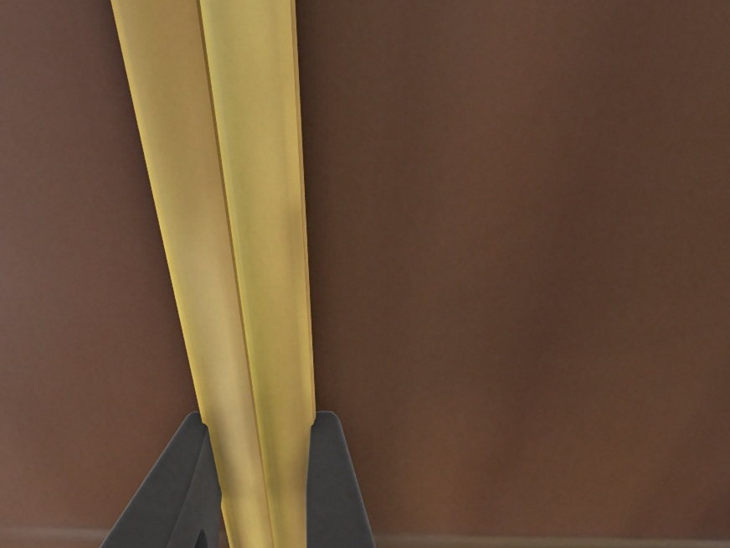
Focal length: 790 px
From where this photo was taken, how far away is the spot at (x=425, y=344)?
a: 5.8 cm
b: 3.0 cm
c: 11.2 cm
Answer: c
Identify whichever of the spot at (x=21, y=257) and the spot at (x=153, y=75) lies farther from the camera.
a: the spot at (x=153, y=75)
b: the spot at (x=21, y=257)
Answer: b
At what distance from the camera does the spot at (x=665, y=271) appear?
a: 10.3 cm
b: 18.7 cm
c: 5.6 cm
Answer: a
What's the range from the camera to the spot at (x=685, y=194)?
a: 68.7 cm
b: 9.4 cm
c: 18.3 cm
d: 35.4 cm
Answer: b
Need depth of the spot at (x=189, y=422) from the camera.
a: 20.7 cm
b: 10.2 cm
c: 41.9 cm
d: 5.1 cm
Answer: b
What's the depth of the spot at (x=453, y=265) in this frame?
a: 10.2 cm
b: 3.1 cm
c: 5.6 cm
Answer: a
